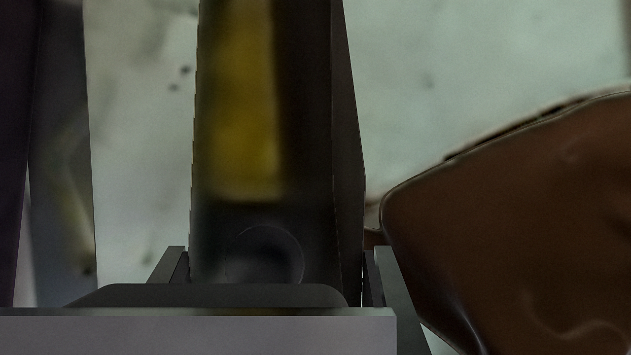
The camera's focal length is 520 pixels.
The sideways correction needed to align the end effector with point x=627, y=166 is 18 cm right.
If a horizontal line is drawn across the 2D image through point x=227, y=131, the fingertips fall below it.
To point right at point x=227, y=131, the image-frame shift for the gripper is up.
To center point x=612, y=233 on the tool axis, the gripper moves 17 cm right and 6 cm down.
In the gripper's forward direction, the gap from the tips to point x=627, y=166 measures 16 cm.
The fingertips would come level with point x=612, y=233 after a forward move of 13 cm.
